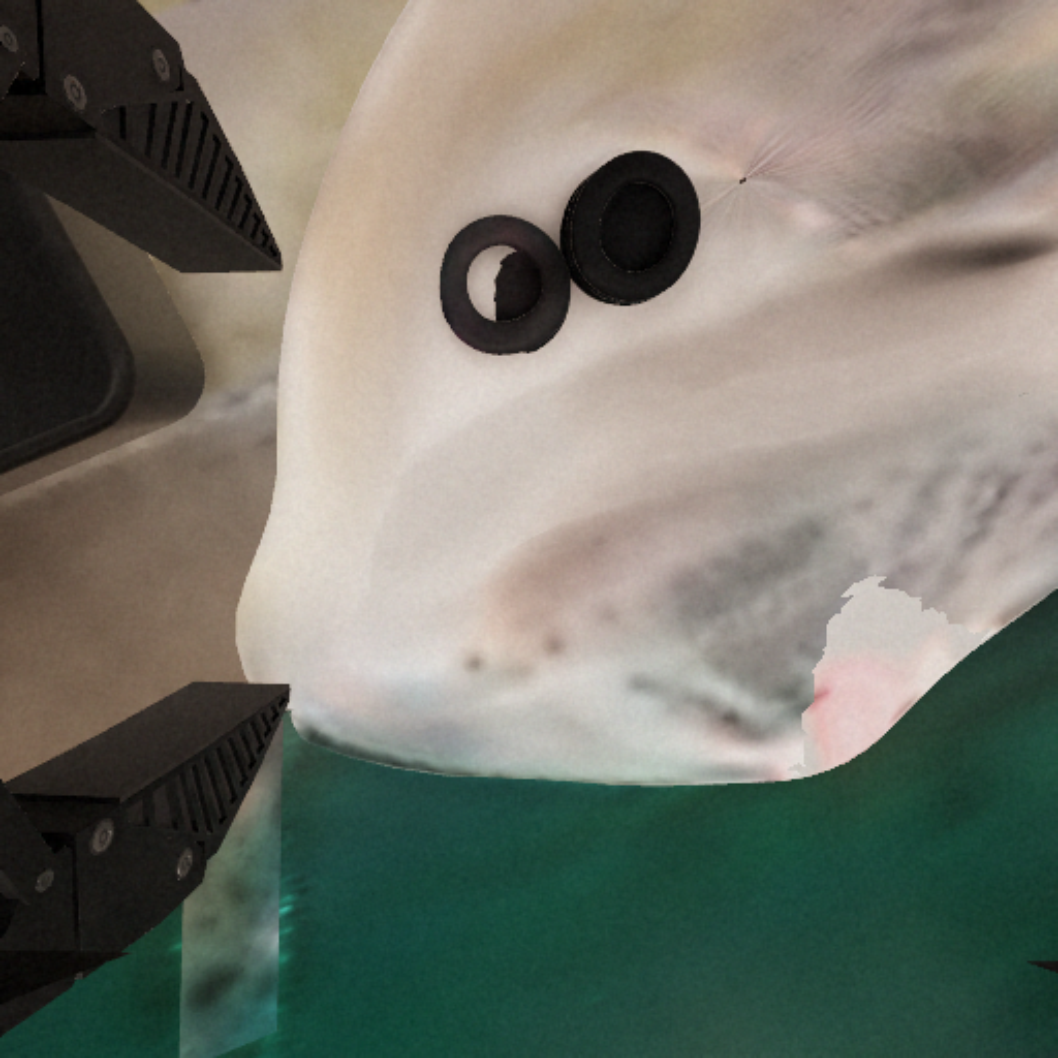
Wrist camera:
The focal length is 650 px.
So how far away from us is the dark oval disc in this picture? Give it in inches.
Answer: Roughly 18.2 inches
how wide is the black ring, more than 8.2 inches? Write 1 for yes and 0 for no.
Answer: 0
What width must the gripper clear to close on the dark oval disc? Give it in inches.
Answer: Roughly 3.7 inches
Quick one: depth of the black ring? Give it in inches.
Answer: Roughly 18.3 inches
